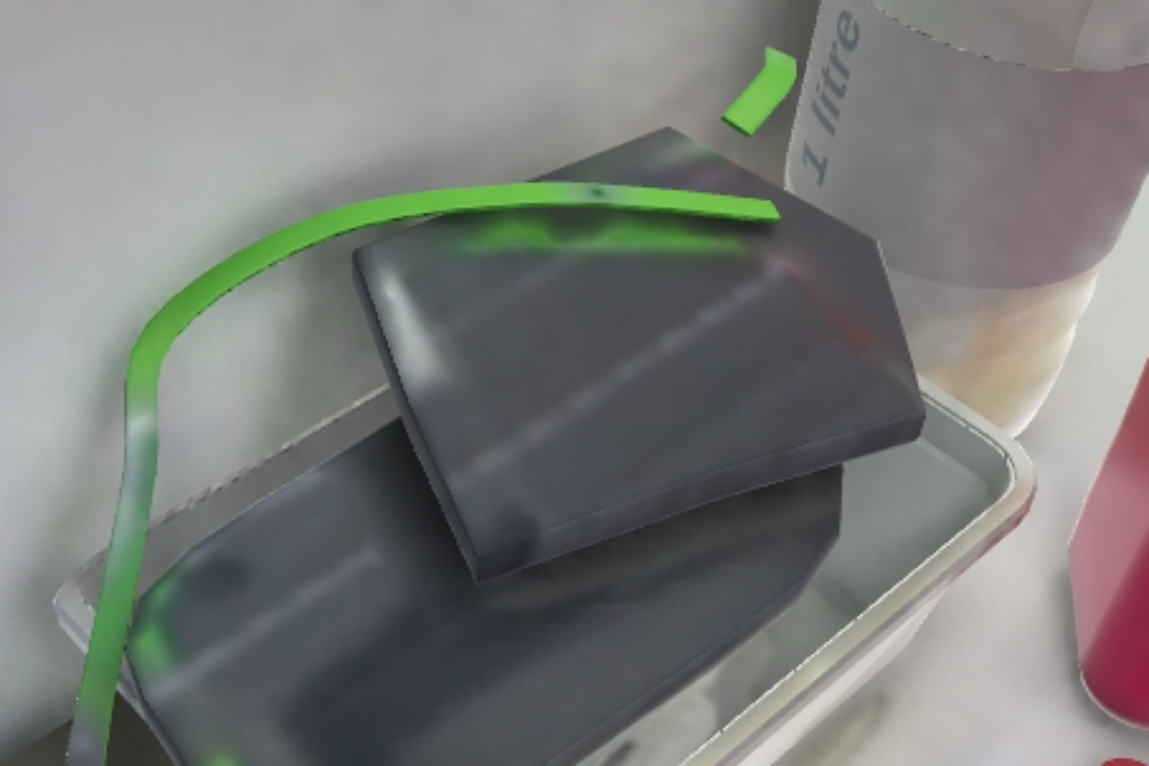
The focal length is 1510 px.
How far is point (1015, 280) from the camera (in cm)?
33.4
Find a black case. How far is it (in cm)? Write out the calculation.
Position in the image: (417, 642)
Edges: (360, 303), (676, 697)
Span in the image = √((676 - 360)² + (697 - 303)²) = 505 px
Real span ≈ 8.5 cm
Distance = focal length · real span / span in the image = 1510 · 8.5 / 505 = 25.4 cm
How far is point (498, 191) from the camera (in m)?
0.259
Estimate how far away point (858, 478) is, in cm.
33.6
